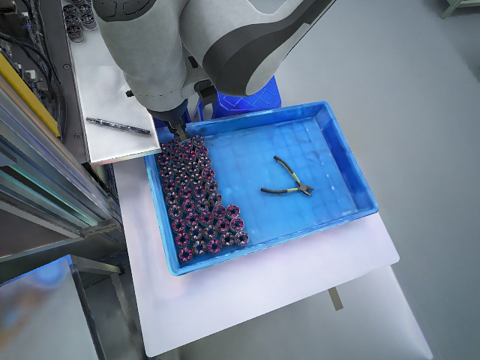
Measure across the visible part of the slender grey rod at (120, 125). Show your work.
Real size ~ 12.1 cm
Edge pixels: (95, 120), (149, 132)
Size in pixels = sqrt((149 - 95)**2 + (132 - 120)**2) = 55 px
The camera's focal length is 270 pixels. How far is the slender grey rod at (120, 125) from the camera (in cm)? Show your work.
Distance from the camera = focal length * real size / size in pixels = 270 * 12.1 / 55 = 59.4 cm
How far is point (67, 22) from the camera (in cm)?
67.9
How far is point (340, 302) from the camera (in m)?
1.366
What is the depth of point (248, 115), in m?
0.765
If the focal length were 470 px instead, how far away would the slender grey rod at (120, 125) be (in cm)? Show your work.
Distance from the camera = focal length * real size / size in pixels = 470 * 12.1 / 55 = 103.4 cm
